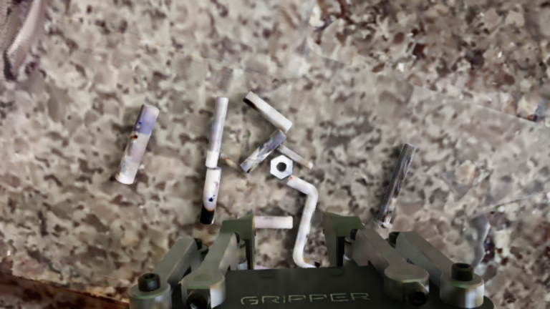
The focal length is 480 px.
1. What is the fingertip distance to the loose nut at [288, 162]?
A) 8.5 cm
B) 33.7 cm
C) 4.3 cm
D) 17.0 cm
C
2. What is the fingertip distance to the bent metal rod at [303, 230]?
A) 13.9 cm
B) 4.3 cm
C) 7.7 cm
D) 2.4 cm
B
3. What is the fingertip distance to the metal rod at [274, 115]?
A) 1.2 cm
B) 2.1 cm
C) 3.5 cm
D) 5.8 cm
D
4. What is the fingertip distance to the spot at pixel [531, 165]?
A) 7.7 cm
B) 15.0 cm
B
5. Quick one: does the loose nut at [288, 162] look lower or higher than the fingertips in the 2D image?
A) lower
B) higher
B
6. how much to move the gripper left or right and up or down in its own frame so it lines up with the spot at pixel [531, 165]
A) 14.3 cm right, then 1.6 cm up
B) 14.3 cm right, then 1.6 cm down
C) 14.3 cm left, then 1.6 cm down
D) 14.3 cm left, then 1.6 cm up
A
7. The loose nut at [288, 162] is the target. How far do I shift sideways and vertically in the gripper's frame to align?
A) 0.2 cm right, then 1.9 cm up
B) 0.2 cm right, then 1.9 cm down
A
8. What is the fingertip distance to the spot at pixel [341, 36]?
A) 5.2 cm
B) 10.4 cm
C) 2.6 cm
B
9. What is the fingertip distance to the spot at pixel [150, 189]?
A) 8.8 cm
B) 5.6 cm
A
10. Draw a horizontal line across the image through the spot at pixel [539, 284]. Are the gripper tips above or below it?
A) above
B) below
A
